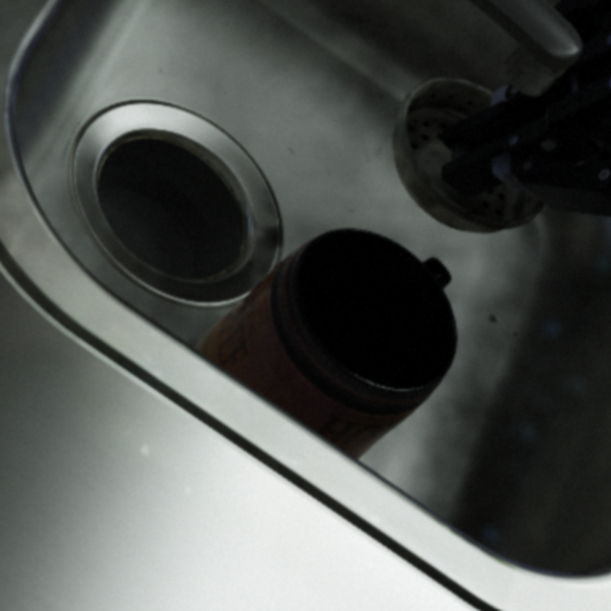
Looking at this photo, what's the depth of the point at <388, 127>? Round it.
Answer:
about 5 feet
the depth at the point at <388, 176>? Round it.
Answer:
about 5 feet
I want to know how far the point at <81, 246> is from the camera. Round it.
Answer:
about 4 feet
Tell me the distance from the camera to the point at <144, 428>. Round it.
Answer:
about 3 feet
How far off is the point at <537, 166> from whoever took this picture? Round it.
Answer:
about 4 feet
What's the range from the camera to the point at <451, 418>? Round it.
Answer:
about 4 feet
